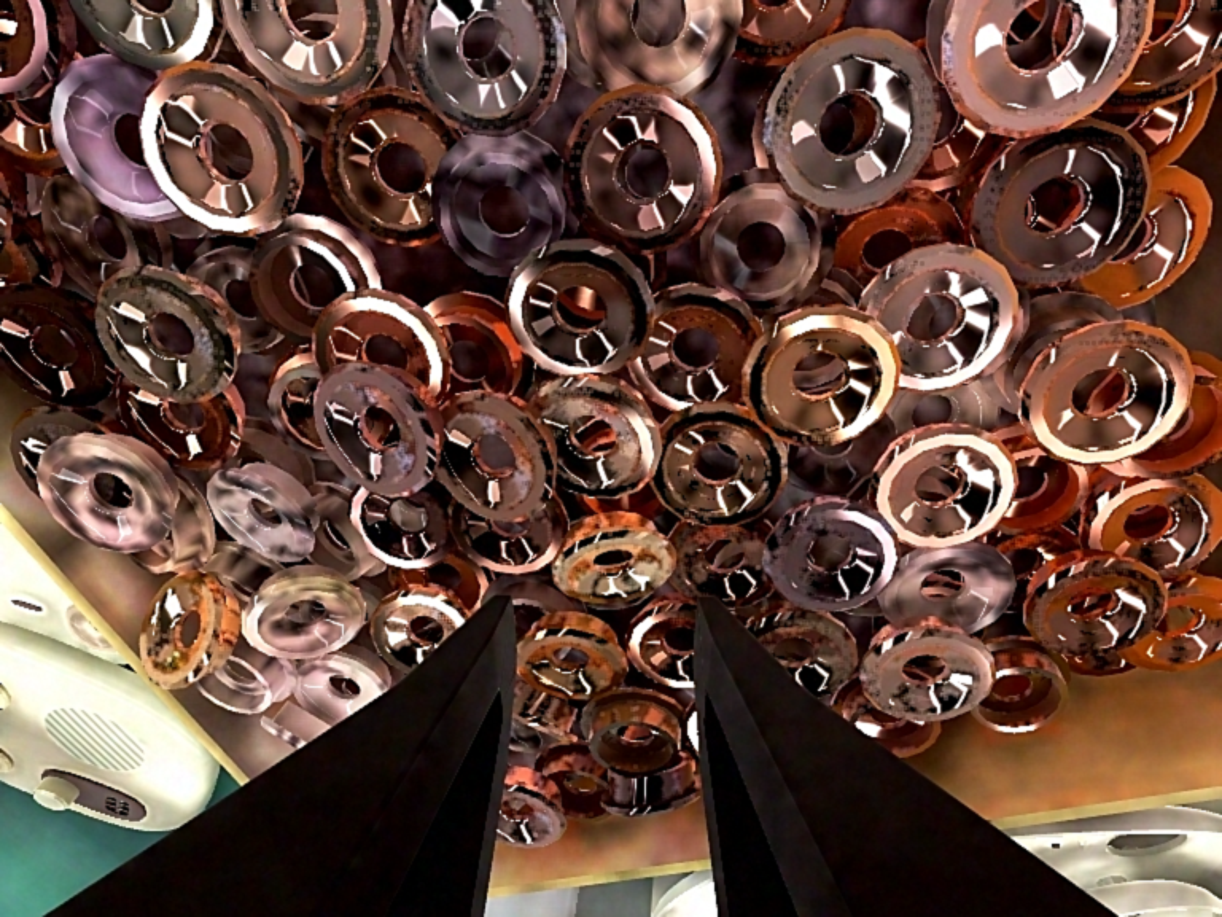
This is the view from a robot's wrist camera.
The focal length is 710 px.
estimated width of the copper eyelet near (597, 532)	2.0 cm
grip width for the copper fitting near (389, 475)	2.0 cm
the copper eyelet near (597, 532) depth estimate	11.2 cm
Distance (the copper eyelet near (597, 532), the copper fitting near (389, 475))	3.3 cm
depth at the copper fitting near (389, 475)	10.5 cm
